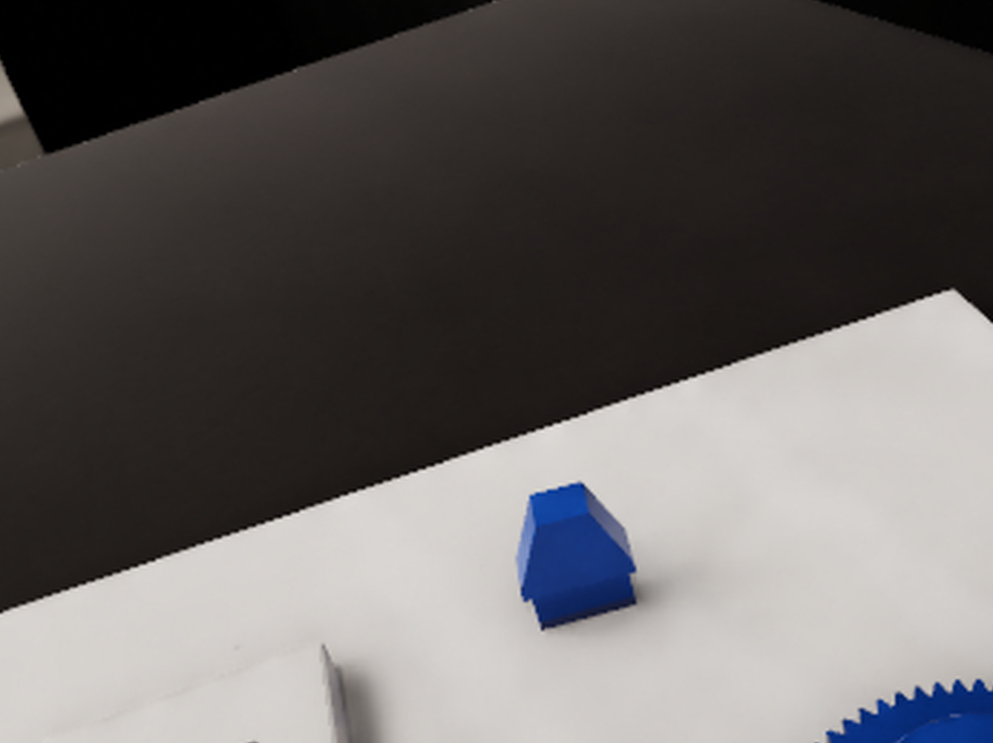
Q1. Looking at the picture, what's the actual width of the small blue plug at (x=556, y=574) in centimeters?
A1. 2.0

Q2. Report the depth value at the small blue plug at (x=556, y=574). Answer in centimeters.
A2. 22.1

